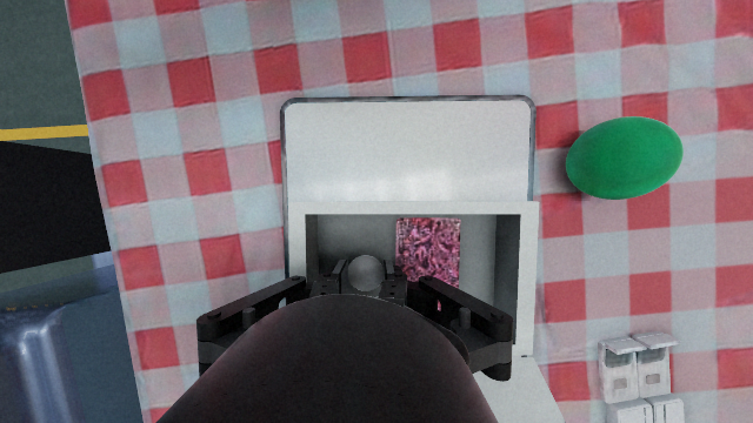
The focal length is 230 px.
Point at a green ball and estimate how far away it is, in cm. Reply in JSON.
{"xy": [611, 146], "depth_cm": 16.3}
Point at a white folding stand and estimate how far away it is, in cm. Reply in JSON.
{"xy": [644, 390], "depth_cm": 22.1}
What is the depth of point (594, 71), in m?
0.21
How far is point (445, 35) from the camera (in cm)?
20.8
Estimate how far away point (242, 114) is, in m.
0.21
